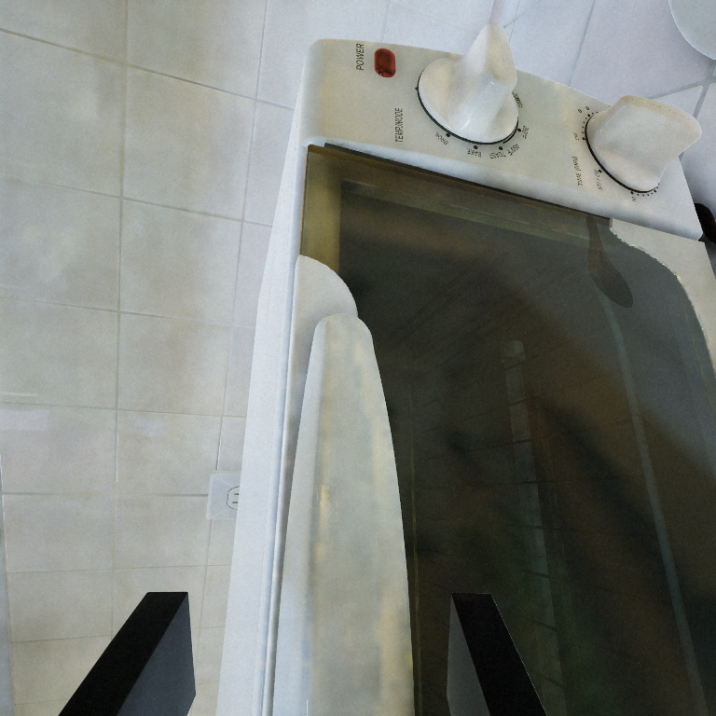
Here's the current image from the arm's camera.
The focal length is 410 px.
Relative to the TCP, is point 274,454 off to the right? Write 1 for yes and 0 for no.
0

Relative to the TCP, is point 607,193 off to the right? Write 1 for yes and 0 for no.
1

Relative to the TCP, is point 262,549 off to the right? Write 1 for yes and 0 for no.
0

